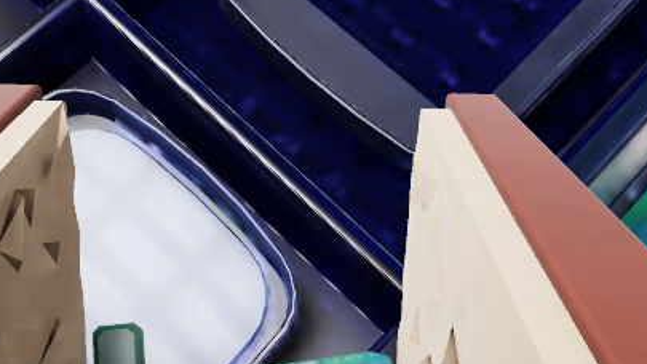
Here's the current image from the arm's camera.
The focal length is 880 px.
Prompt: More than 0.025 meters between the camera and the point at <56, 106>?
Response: Yes

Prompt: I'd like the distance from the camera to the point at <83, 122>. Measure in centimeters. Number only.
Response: 12.8

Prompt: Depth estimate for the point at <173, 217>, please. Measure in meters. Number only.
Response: 0.122

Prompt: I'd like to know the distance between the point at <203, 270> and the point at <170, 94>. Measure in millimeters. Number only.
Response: 25

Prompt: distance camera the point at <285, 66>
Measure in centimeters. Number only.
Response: 12.8

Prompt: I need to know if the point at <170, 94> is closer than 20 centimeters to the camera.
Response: Yes

